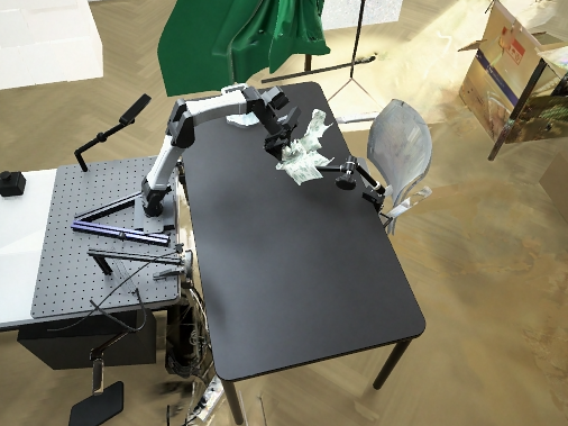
**Question:** what is distance of the white cloth at (311, 146) to the camera
**Answer:** approx. 1.66 metres

**Question:** Quick one: depth of the spot at (66, 353)?
**Answer:** approx. 1.97 metres

**Question:** depth check: the spot at (252, 304) beyond the spot at (58, 350)? True or false?
**Answer:** false

**Question:** How far off is the emergency stop box at (16, 186) from whoever took this picture?
**Answer:** approx. 1.76 metres

**Question:** Can you tell how far the spot at (112, 221) is from the camera?
**Answer:** approx. 1.71 metres

**Question:** If you stretched a string from the white cloth at (311, 146) straight to the emergency stop box at (16, 186), how long would it be?
**Answer:** approx. 1.12 metres

**Question:** what's the real distance the spot at (365, 320) to the spot at (66, 353)
**Answer:** approx. 1.29 metres

